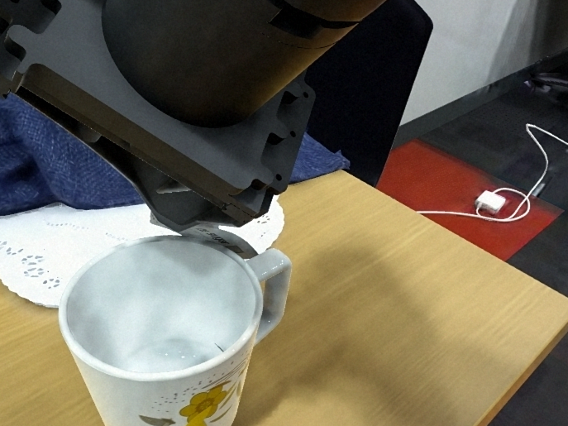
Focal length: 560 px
Prompt: So how much further back is the white doily located at [83, 247] than the white mug located at [163, 365], then? Say it as you would aloud.
Response: Eighty-six millimetres

Prompt: Estimate depth: the surface at [263, 367]. Say it as you would aloud.
Response: Three hundred forty-five millimetres

Prompt: Which one's nearer, the surface at [467, 162] or the surface at [43, 136]?
Response: The surface at [43, 136]

Prompt: Find which of the surface at [212, 55] and the surface at [298, 182] lies farther from the camera.
Response: The surface at [298, 182]

Prompt: Tell me which of the surface at [329, 194] and the surface at [480, 385] is more distant from the lens.
Response: The surface at [329, 194]

